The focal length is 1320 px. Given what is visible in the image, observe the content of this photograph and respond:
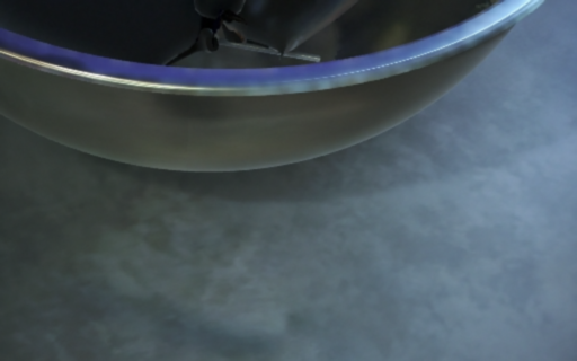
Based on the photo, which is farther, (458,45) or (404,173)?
(404,173)

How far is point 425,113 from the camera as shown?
1.203 ft

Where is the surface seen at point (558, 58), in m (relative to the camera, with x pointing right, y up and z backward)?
(0.079, 0.036, -0.386)

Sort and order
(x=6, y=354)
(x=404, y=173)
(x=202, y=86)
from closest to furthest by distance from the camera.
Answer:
(x=202, y=86) < (x=6, y=354) < (x=404, y=173)

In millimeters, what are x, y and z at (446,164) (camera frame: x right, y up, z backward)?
(42, 4, -355)

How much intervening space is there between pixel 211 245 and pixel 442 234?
0.195 ft

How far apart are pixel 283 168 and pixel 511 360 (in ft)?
0.258

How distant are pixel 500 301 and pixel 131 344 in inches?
3.59

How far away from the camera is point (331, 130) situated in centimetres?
29.0

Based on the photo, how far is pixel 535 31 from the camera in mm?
393

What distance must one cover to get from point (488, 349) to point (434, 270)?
0.026 metres

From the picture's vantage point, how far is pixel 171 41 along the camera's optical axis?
34.4 centimetres

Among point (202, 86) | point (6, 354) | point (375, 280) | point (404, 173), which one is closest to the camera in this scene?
point (202, 86)

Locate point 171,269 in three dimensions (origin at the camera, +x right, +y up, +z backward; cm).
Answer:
(-2.9, -2.2, -32.4)

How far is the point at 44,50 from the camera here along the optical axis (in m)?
0.261

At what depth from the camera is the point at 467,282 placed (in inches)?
12.97

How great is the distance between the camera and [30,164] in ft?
1.123

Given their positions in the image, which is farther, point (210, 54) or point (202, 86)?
point (210, 54)

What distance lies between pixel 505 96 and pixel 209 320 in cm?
11.5

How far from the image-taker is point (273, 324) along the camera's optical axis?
316 mm

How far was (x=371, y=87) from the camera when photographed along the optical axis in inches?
10.97

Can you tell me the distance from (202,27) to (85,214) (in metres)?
0.057

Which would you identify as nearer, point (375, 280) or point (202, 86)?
point (202, 86)
